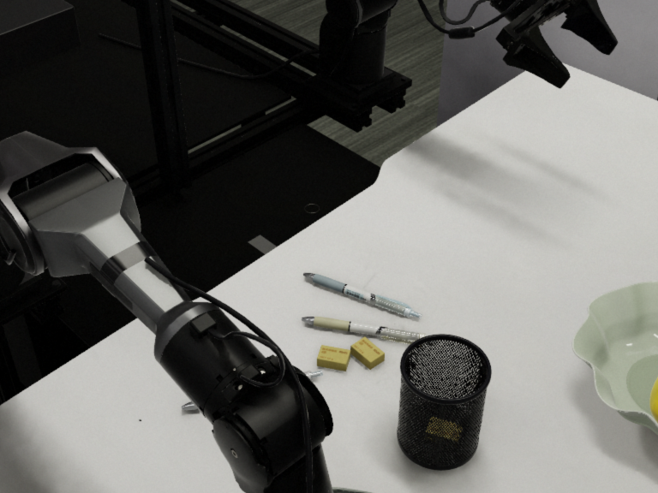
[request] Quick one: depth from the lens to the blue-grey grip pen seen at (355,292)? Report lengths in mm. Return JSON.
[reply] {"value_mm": 1080}
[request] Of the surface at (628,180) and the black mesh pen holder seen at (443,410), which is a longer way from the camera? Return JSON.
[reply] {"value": "surface at (628,180)"}
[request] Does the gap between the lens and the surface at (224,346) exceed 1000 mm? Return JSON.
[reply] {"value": false}
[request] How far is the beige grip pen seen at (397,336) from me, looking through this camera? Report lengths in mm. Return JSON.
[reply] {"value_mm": 1032}
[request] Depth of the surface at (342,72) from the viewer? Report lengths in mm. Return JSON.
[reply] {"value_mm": 1347}
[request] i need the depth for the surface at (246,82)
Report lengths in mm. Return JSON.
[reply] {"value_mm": 1458}
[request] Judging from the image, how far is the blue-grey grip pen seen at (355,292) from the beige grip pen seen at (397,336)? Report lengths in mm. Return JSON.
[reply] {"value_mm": 80}
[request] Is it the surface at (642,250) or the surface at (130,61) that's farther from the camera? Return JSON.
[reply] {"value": "surface at (130,61)"}
